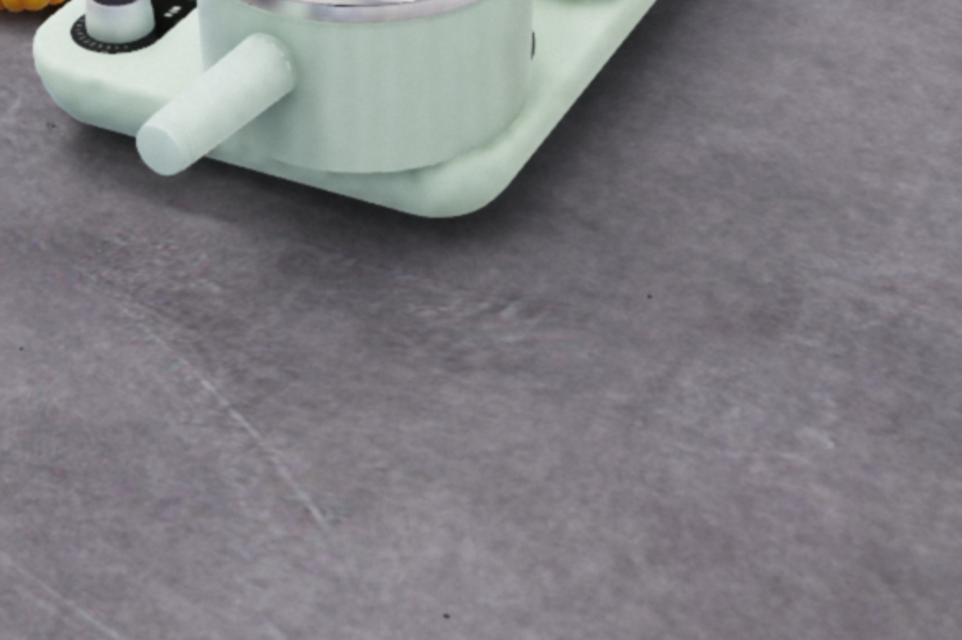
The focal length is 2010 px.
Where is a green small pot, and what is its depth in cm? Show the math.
Location: (381, 40)
Edge pixels: (198, 19), (532, 17)
Span in the image = sqrt((532 - 198)^2 + (19 - 17)^2) = 334 px
Actual span: about 15.3 cm
Depth = focal length * actual span / span in the image = 2010 * 15.3 / 334 = 92.1 cm
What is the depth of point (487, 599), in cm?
77.3
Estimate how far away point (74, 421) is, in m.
0.864
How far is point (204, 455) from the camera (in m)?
0.844
